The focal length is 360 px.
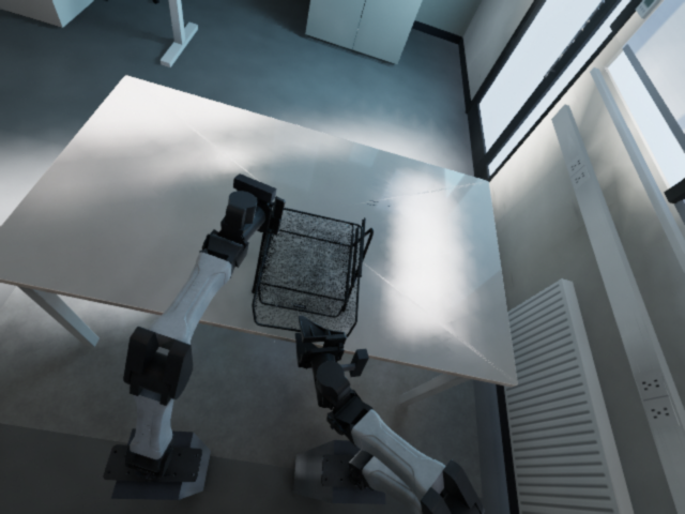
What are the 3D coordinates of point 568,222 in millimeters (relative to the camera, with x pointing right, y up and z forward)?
(1110, 170, 1755)

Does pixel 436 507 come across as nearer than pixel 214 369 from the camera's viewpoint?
Yes

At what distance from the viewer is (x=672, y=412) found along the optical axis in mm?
1096

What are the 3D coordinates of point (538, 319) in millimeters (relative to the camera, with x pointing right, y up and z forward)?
(920, -293, 1677)

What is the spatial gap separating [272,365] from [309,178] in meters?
0.923

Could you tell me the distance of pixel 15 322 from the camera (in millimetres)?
1566

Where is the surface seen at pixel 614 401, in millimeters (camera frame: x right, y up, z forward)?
(1003, -530, 1318)

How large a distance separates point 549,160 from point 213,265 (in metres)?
2.015

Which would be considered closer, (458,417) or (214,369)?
(214,369)

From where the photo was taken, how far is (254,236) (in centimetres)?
122.6

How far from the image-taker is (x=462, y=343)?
1211 millimetres

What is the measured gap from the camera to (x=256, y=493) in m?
1.467

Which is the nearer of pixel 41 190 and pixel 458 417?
pixel 41 190

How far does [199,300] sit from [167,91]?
1.228 meters

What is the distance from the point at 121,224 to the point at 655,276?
6.007ft

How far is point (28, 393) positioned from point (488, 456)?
206.7cm

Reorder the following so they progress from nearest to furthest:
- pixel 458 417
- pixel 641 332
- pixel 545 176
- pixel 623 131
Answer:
pixel 641 332 → pixel 623 131 → pixel 458 417 → pixel 545 176

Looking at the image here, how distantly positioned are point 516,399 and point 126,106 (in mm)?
2104

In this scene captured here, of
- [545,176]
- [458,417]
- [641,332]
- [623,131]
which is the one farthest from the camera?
[545,176]

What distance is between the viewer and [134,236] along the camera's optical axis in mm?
1119

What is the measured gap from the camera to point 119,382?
1547 mm

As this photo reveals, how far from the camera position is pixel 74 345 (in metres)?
1.578

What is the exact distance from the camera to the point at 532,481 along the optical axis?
1491 mm
